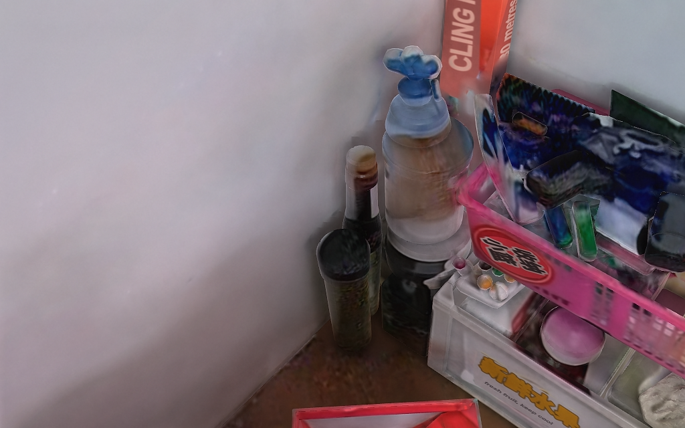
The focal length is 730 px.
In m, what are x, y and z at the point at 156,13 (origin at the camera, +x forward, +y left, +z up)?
(0.526, 0.133, 0.144)

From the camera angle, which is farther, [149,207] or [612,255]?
[612,255]

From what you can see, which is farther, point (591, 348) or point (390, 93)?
point (390, 93)

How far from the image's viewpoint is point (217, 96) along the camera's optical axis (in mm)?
617

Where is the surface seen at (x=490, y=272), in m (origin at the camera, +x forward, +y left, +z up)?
(0.827, -0.167, -0.066)

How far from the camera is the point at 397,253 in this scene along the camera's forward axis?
86.6 centimetres

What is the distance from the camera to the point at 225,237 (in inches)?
28.54

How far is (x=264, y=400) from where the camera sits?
3.017 feet

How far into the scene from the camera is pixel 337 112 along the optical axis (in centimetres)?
77.5

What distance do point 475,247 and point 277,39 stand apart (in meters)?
0.313

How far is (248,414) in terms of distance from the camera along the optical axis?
90.9 cm

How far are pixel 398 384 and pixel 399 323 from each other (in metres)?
0.076

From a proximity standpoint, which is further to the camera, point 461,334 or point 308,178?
point 461,334

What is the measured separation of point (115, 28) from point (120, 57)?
0.022 metres

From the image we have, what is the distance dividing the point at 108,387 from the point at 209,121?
0.274 meters

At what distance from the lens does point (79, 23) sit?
48.1cm

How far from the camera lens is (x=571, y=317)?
780 millimetres
